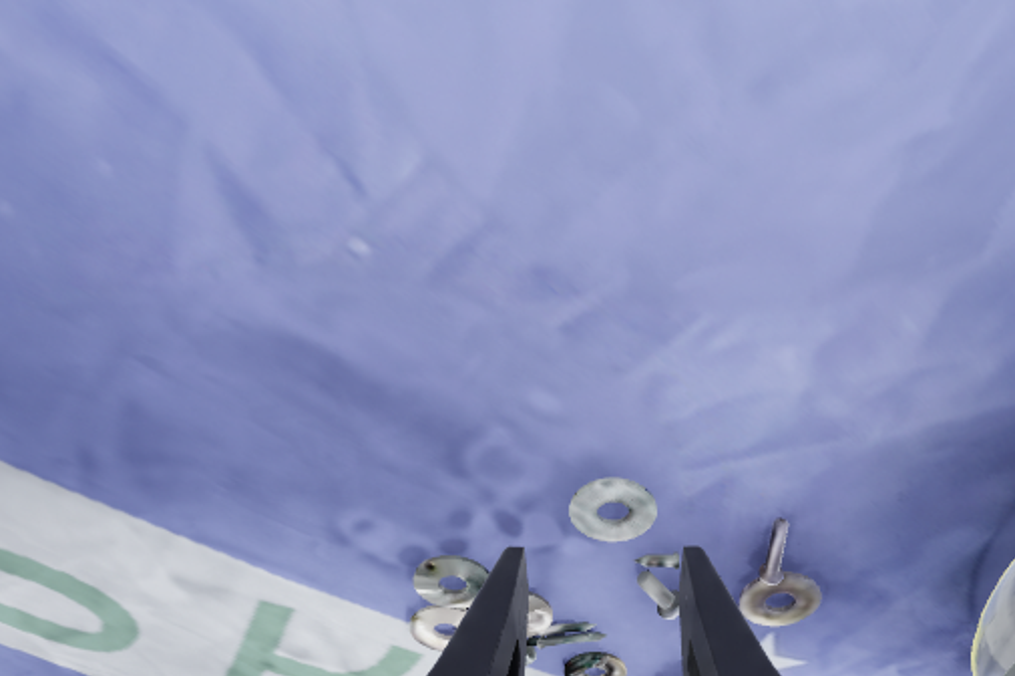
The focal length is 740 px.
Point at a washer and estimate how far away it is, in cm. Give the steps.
Pixel: (616, 674)
Edge pixels: (563, 670), (627, 670)
Size in pixels = 627 - 563 = 64 px
Physical size ≈ 1.5 cm
Distance = focal length · physical size / size in pixels = 740 · 1.5 / 64 = 17.3 cm
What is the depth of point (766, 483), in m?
0.140
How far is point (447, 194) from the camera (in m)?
0.105
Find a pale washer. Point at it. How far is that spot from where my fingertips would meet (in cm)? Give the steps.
Where the fingertips would meet: pixel (604, 567), depth ≈ 13.0 cm
Pale washer: pixel (585, 520), depth ≈ 14.2 cm
Ahead = object depth - fingertip depth = 14.2 - 13.0 = 1.2 cm
Right of the fingertips ≈ -0.4 cm
Down from the fingertips ≈ -0.6 cm
Distance = √(ahead² + right² + down²) = √(1.2² + (-0.4)² + (-0.6)²) = 1.4 cm
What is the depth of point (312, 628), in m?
0.167
